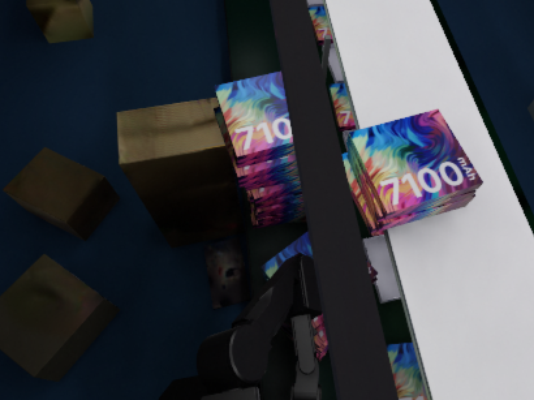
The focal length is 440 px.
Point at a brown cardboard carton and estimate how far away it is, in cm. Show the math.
Position in the image: (81, 190)
Edge pixels: (47, 221), (77, 163)
Size in pixels = sqrt((77 - 47)^2 + (221 - 163)^2) = 65 px
Actual size ≈ 36.0 cm
Depth = focal length * actual size / size in pixels = 440 * 36.0 / 65 = 243.7 cm
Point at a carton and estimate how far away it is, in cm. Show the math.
Position in the image: (55, 299)
Edge pixels: (10, 286), (84, 350)
Size in pixels = sqrt((84 - 10)^2 + (350 - 286)^2) = 98 px
Actual size ≈ 45.6 cm
Depth = focal length * actual size / size in pixels = 440 * 45.6 / 98 = 204.7 cm
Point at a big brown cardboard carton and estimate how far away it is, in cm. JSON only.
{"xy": [156, 143], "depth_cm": 171.0}
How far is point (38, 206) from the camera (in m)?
2.22
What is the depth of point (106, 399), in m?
2.05
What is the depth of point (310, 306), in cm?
117.6
